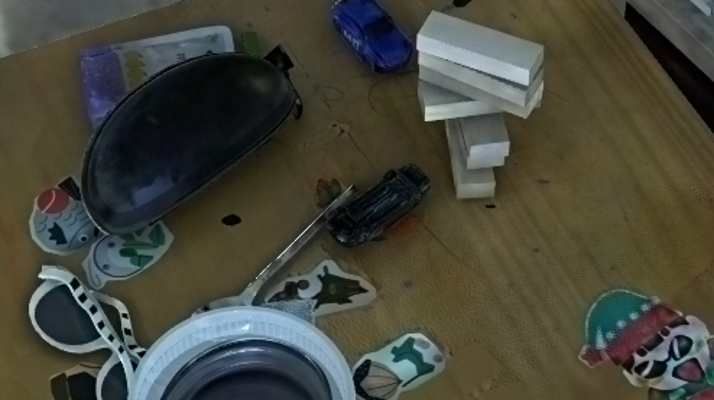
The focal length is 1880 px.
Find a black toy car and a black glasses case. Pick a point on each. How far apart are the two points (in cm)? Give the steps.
Black toy car: at (344, 223), depth ≈ 119.2 cm
Black glasses case: at (201, 126), depth ≈ 120.5 cm
Gap across the image ≈ 10.9 cm
Depth gap = 120.5 - 119.2 = 1.3 cm
Total distance = √(gap across the image² + depth gap²) = √(10.9² + 1.3²) = 11.0 cm
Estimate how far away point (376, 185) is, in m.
1.207
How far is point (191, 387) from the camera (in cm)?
100.9
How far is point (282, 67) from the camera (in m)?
1.241
